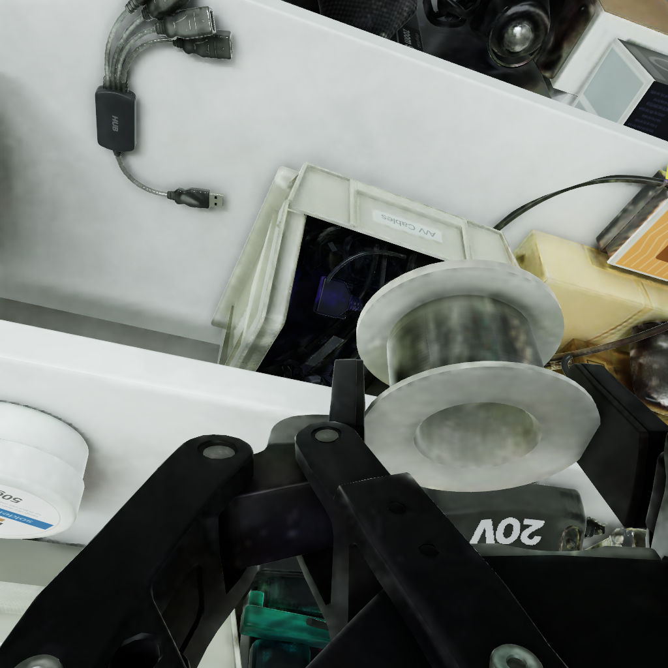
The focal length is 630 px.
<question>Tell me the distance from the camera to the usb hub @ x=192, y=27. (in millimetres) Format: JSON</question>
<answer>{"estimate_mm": 425}</answer>
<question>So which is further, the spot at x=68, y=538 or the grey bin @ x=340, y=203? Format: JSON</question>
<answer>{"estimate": "grey bin @ x=340, y=203"}</answer>
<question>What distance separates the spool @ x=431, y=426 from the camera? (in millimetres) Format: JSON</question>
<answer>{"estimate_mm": 158}</answer>
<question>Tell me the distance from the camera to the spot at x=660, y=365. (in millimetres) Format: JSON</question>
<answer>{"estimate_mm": 576}</answer>
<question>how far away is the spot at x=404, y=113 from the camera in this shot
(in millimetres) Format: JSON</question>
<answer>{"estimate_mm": 497}</answer>
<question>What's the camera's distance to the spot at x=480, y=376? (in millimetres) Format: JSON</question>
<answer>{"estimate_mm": 126}</answer>
